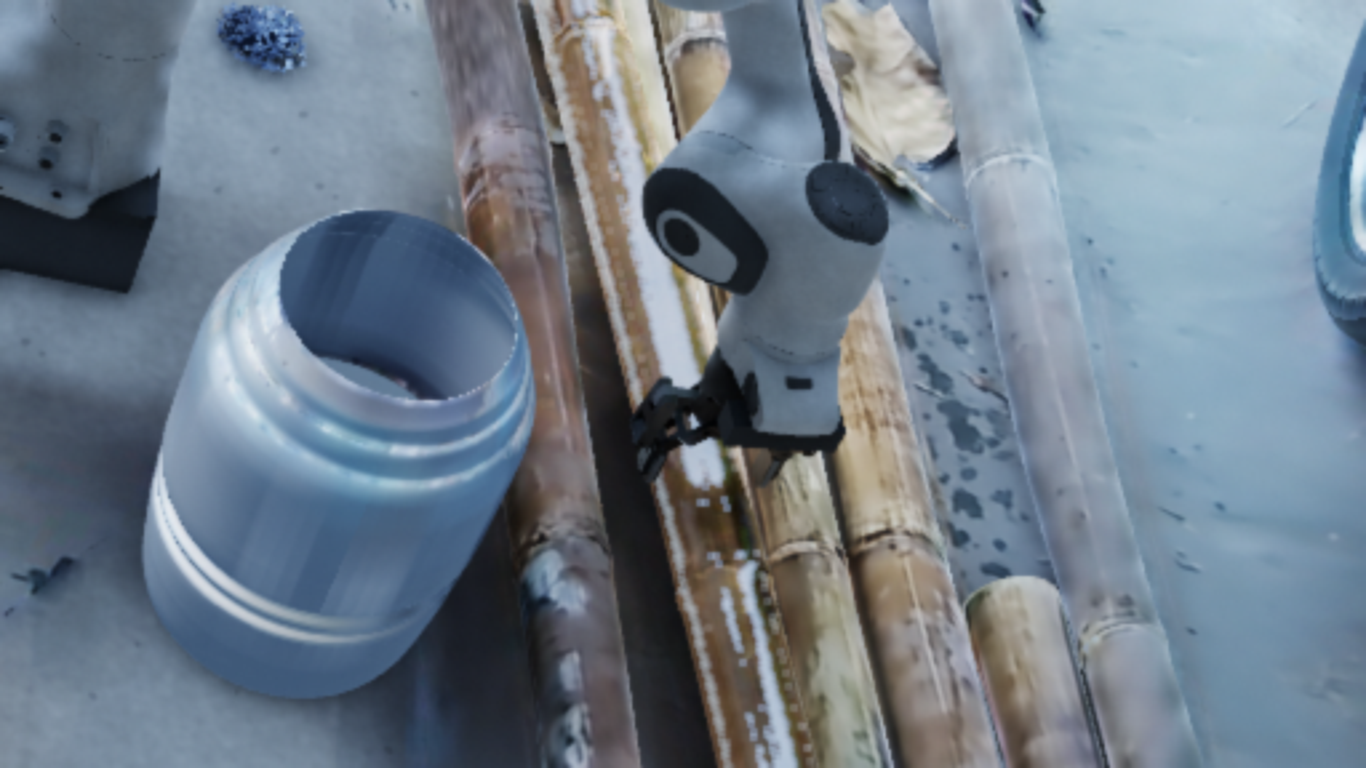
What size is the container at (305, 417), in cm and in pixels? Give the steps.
Real size: about 37.2 cm
Edges: (218, 676), (444, 226)
Apparent size = sqrt((444 - 218)^2 + (676 - 226)^2) = 504 px
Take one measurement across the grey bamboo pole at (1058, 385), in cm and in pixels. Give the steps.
Real size: about 7.2 cm
Edges: (1009, 398), (1093, 377)
Apparent size = sqrt((1093 - 1009)^2 + (398 - 377)^2) = 87 px
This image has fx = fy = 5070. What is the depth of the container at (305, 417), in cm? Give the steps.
Distance from the camera = focal length * real size / apparent size = 5070 * 37.2 / 504 = 374.2 cm
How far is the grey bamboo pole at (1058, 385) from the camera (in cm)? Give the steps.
Distance from the camera = focal length * real size / apparent size = 5070 * 7.2 / 87 = 419.6 cm
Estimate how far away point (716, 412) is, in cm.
382.7
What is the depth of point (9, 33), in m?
3.811
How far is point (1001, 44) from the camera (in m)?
4.347
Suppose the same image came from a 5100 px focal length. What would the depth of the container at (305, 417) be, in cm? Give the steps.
Distance from the camera = focal length * real size / apparent size = 5100 * 37.2 / 504 = 376.4 cm
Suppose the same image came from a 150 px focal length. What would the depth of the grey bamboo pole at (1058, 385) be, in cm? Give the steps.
Distance from the camera = focal length * real size / apparent size = 150 * 7.2 / 87 = 12.4 cm
